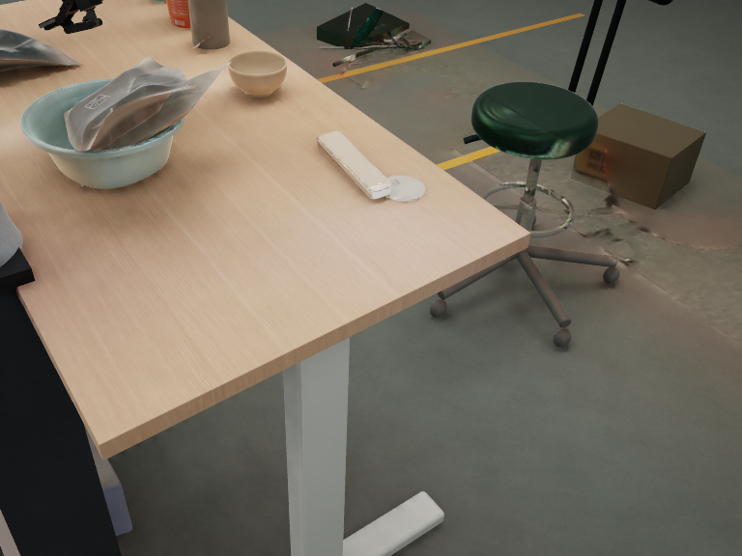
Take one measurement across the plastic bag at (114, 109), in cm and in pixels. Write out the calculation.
Real span ~ 17.5 cm
Edge pixels: (68, 140), (175, 68)
Apparent span = sqrt((175 - 68)**2 + (140 - 68)**2) = 129 px
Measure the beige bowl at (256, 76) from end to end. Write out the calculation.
Real span ~ 9.4 cm
Edge pixels: (229, 73), (285, 73)
Apparent span = 285 - 229 = 56 px
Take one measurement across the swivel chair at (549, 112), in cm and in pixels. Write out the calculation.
Real span ~ 27.9 cm
Edge pixels: (479, 94), (597, 124)
Apparent span = sqrt((597 - 479)**2 + (124 - 94)**2) = 122 px
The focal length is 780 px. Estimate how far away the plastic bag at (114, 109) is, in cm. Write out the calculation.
Depth = focal length * real span / apparent span = 780 * 17.5 / 129 = 105.8 cm
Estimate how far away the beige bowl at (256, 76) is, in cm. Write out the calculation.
Depth = focal length * real span / apparent span = 780 * 9.4 / 56 = 130.9 cm
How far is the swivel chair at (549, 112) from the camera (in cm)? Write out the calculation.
Depth = focal length * real span / apparent span = 780 * 27.9 / 122 = 178.4 cm
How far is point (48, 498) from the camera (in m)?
1.18
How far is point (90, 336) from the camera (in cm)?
87.3
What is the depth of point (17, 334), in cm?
98.8
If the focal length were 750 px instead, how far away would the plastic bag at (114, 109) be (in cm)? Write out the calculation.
Depth = focal length * real span / apparent span = 750 * 17.5 / 129 = 101.7 cm
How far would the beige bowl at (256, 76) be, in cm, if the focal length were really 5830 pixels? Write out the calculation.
Depth = focal length * real span / apparent span = 5830 * 9.4 / 56 = 978.6 cm
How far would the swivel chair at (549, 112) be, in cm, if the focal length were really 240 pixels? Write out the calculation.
Depth = focal length * real span / apparent span = 240 * 27.9 / 122 = 54.9 cm
